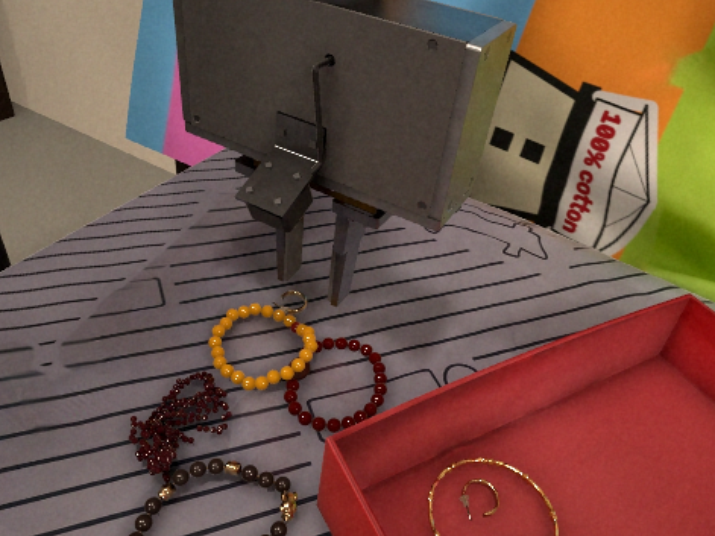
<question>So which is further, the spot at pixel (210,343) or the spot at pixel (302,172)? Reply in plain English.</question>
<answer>The spot at pixel (210,343) is the more distant one.</answer>
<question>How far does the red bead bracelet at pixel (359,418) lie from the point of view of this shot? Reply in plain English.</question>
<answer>Close to 12.2 inches.</answer>
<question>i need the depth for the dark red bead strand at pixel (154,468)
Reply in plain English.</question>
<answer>About 10.4 inches.</answer>
